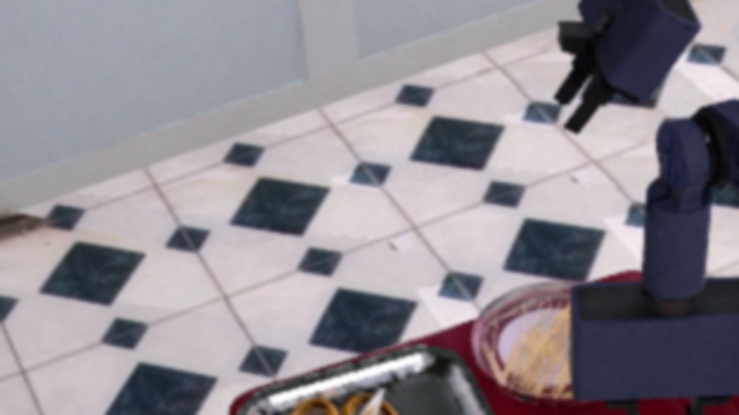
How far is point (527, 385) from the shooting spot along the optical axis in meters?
1.412

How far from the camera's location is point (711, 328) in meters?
1.205

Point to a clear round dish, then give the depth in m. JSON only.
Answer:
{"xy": [503, 347], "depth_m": 1.452}

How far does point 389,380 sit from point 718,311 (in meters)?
0.339

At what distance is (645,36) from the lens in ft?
4.655

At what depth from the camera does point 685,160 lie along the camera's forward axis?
43.65 inches

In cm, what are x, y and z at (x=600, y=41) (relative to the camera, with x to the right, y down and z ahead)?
(21.1, -15.1, 148.5)

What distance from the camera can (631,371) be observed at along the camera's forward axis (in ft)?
4.047

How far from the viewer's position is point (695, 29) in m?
1.418

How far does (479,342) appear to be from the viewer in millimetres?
1458

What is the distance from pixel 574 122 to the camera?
151.7 cm

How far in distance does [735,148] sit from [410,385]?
42.9 centimetres

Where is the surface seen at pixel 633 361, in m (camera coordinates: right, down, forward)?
(0.202, 0.118, 1.227)
